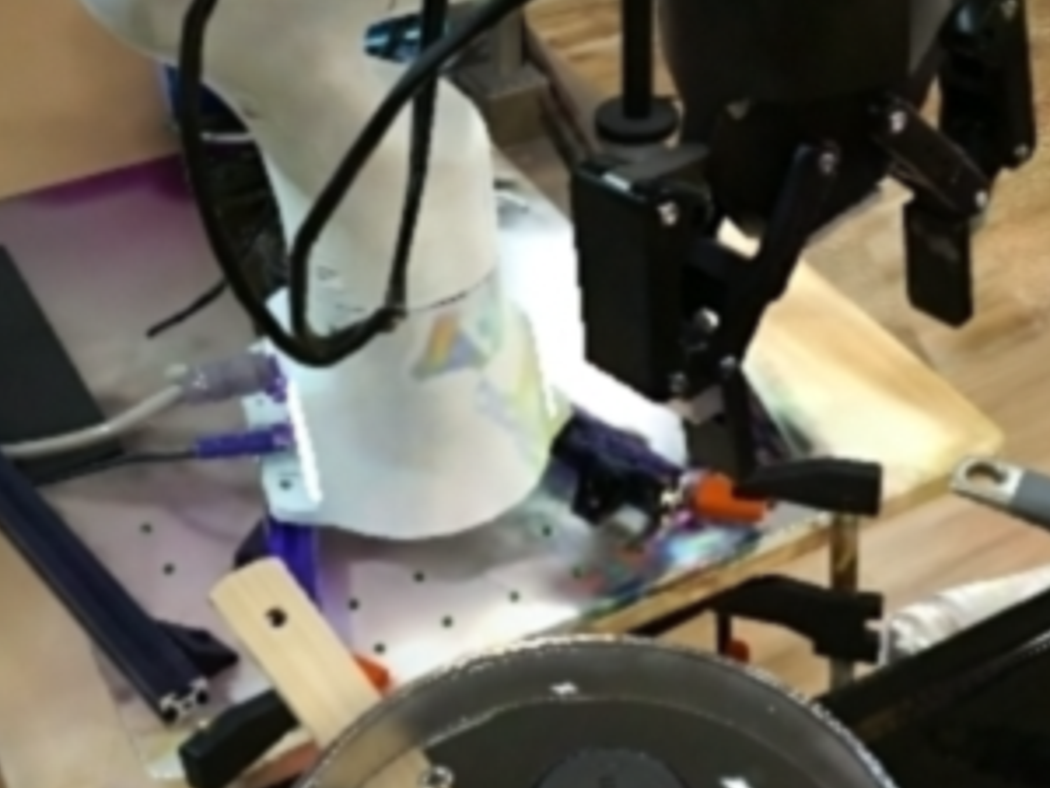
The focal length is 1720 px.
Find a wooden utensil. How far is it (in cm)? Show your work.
Position in the image: (316, 702)
Edges: (262, 672), (327, 623)
Size in pixels = √((327 − 262)² + (672 − 623)²) = 81 px
Actual size ≈ 2.7 cm
Depth = focal length × actual size / size in pixels = 1720 × 2.7 / 81 = 57.3 cm
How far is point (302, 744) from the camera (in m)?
0.90
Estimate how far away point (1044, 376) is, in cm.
243.5
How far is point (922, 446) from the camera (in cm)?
109.0
